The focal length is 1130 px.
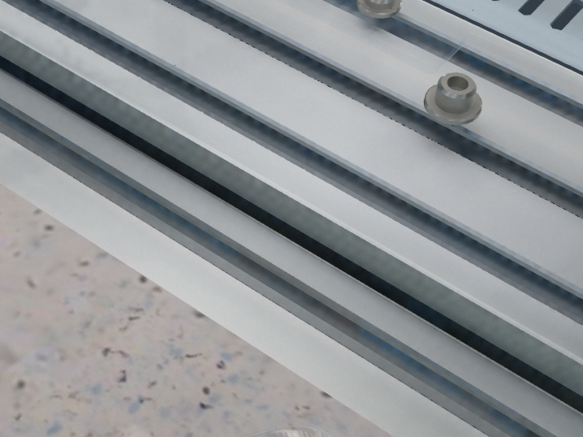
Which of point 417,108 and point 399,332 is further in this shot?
point 417,108

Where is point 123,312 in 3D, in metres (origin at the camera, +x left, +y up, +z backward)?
(0.039, -0.022, -0.259)

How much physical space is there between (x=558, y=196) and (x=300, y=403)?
0.329 ft

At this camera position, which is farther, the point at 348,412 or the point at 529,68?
the point at 529,68

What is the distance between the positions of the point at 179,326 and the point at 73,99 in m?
0.106

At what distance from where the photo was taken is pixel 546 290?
0.282 m

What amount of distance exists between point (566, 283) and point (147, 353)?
0.333ft

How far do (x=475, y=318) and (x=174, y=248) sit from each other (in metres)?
0.077

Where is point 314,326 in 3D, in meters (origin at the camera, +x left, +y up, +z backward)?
(-0.006, -0.027, -0.287)

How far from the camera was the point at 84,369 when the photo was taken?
24.8cm

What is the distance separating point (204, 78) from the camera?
31.4 centimetres

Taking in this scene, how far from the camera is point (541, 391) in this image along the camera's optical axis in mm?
268

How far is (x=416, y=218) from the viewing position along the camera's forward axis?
295 millimetres

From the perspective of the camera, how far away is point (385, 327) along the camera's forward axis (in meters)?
0.277

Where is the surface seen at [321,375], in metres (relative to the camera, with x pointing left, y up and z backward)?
(-0.007, -0.037, -0.266)

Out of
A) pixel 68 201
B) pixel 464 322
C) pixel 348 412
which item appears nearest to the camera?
pixel 348 412

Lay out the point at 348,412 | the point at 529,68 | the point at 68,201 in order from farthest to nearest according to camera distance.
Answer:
the point at 529,68, the point at 68,201, the point at 348,412

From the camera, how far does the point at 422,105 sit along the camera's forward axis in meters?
0.312

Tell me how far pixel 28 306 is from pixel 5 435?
3.4 centimetres

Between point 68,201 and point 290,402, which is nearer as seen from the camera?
point 290,402

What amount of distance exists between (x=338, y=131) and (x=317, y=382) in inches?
2.88

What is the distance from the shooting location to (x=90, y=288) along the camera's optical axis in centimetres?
26.2

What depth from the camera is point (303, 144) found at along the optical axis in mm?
302
